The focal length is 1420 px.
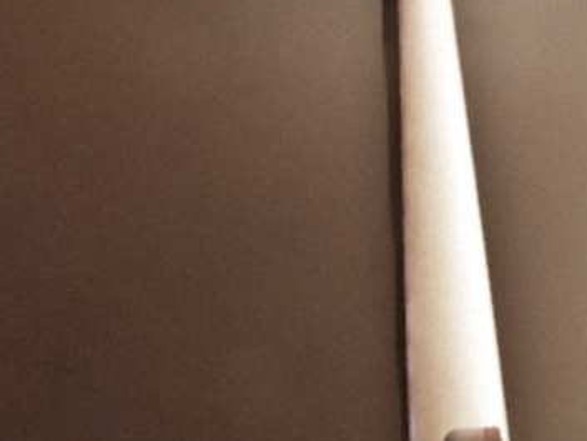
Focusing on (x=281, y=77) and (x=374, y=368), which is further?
(x=281, y=77)

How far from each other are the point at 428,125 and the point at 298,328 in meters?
0.046

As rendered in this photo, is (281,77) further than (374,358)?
Yes

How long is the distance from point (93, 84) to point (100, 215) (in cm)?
2.9

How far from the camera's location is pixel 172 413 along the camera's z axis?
0.853 ft

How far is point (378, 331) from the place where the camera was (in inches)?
10.34

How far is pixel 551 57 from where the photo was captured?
11.14 inches

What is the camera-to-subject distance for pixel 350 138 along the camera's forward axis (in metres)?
0.279

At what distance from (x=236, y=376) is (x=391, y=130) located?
2.28 inches

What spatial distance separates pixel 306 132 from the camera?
281 millimetres

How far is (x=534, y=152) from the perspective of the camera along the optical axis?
0.275 metres

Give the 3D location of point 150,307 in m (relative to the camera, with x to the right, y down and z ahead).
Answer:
(-0.027, 0.016, 0.269)

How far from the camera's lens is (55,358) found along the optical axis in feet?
0.873

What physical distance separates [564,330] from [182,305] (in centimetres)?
7.2

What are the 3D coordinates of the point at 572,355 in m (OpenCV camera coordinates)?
(0.051, 0.025, 0.257)

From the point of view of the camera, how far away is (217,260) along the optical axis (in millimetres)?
271

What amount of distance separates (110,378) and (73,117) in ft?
0.182

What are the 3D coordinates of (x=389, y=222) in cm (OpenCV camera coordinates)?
(1.8, 0.0, 27.1)

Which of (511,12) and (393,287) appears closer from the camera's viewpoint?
(393,287)

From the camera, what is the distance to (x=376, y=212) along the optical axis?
0.273 meters

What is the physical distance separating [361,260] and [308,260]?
0.010 m
